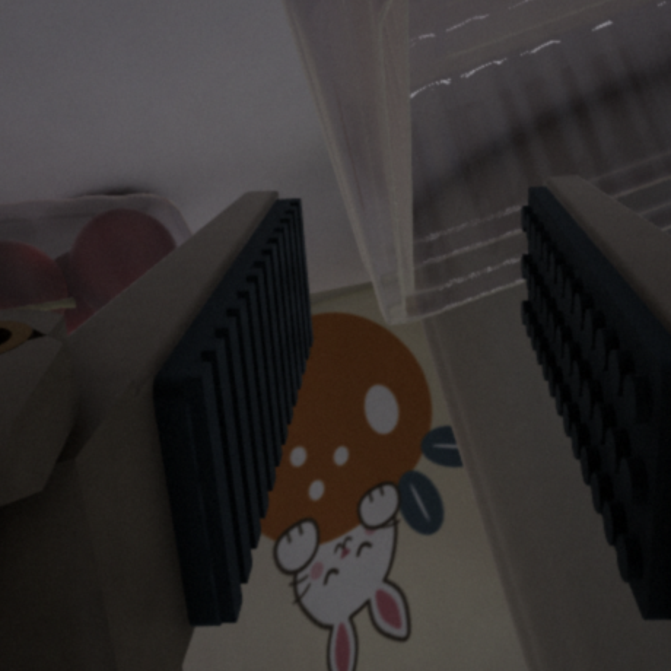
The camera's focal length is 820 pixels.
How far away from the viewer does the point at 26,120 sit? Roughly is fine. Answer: approximately 18 cm
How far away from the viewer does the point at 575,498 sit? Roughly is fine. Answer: approximately 29 cm
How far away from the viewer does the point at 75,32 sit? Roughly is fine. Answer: approximately 15 cm
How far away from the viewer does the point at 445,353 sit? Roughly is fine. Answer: approximately 34 cm
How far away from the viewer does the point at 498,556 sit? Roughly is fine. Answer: approximately 34 cm
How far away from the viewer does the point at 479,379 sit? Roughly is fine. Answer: approximately 32 cm
